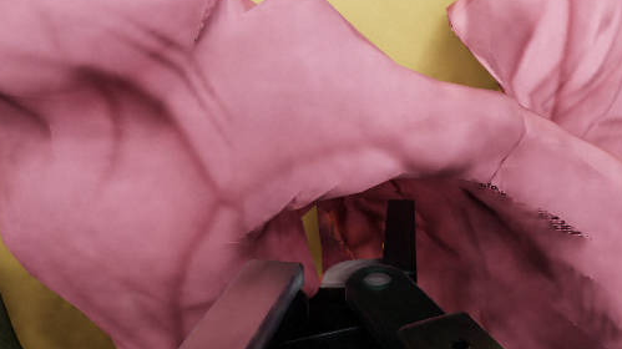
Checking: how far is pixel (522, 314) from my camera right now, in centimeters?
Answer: 13.8
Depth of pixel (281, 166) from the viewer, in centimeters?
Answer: 11.8
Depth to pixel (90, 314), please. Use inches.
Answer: 5.5
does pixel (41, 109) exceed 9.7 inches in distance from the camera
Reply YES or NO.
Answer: NO
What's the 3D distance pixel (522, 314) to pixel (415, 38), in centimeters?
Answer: 11.9
